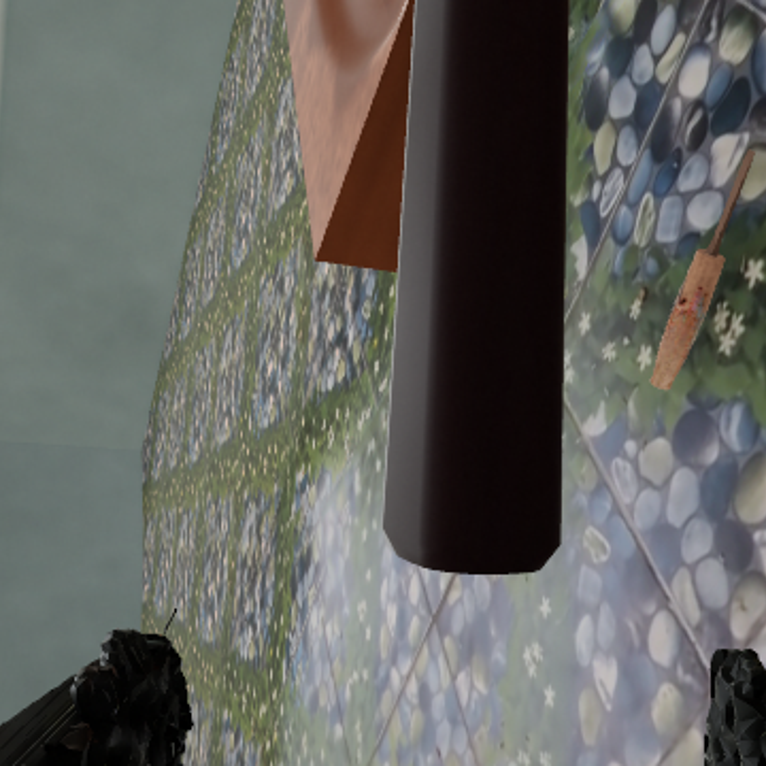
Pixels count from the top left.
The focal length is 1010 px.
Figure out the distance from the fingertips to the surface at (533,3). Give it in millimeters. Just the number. 74
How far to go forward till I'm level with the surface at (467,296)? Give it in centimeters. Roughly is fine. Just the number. 3
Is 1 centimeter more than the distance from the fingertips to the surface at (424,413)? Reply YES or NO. NO
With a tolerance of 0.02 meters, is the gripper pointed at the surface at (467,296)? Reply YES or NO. NO
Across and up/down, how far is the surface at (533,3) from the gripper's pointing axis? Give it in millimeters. 9 to the right and 58 up
